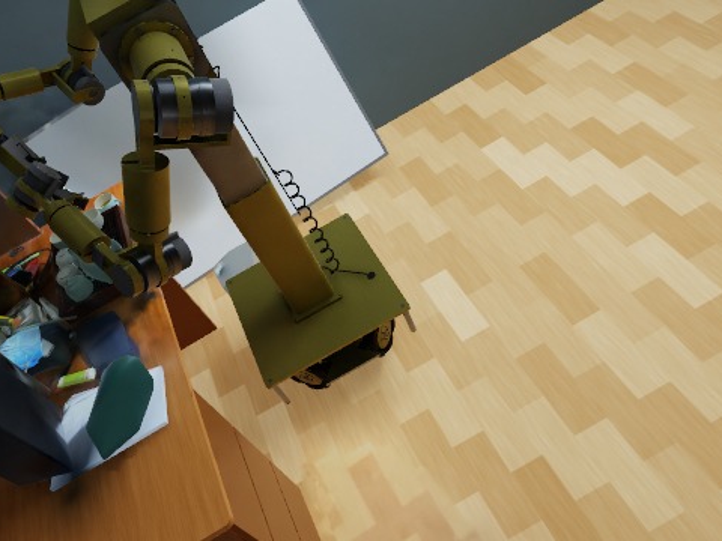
Which is the far one, the spot at (378, 331) or the spot at (74, 320)?
the spot at (378, 331)
Which of these two is further from the camera: the spot at (29, 438), the spot at (87, 344)?
Probably the spot at (87, 344).
How far from the camera would you say the spot at (279, 232) is? Round it.
Its depth is about 1.8 meters.
Tell me the distance from the viewpoint to the spot at (89, 36). Round it.
It's 1.7 meters away.
How far is the spot at (348, 359) from where the picture was taken? Round it.
I'd say 2.1 meters.
